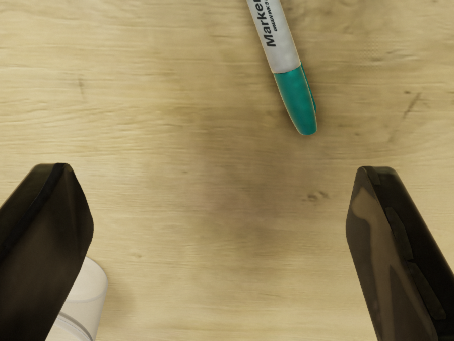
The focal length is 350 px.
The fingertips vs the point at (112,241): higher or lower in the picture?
higher
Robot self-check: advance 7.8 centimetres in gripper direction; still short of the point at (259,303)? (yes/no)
yes
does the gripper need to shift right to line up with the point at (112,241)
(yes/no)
no
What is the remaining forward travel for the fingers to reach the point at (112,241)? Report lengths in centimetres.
15.8 centimetres
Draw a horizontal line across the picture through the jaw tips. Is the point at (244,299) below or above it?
below
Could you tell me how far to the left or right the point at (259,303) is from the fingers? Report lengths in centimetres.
right by 1.5 centimetres
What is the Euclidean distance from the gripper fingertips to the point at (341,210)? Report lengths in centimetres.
24.6 centimetres
